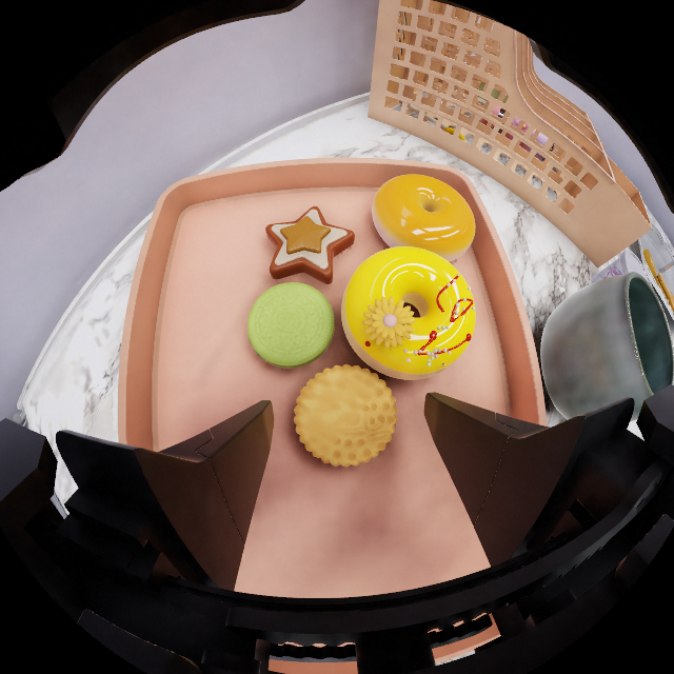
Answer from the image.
> Do you know how far the fingertips are from the green round cookie at <292, 326>?
around 2.0 inches
> How far are you from the orange divided storage rack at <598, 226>? Measure from the fingertips.
around 11.6 inches
> How deep is the brown star cookie at <310, 232> relative to the fingertips, in the gripper's pointing direction?
around 2.1 inches
> What forward advance puts the fingertips level with the round sandwich cookie at <361, 407>?
around 0.4 inches
> In the gripper's own coordinates, how far up or down is the orange donut at <434, 201> from its approach axis?
up by 4.0 inches
> Quick one: in the hand's frame, is the brown star cookie at <310, 232> up or down from the tool line, and how far?
up by 3.1 inches
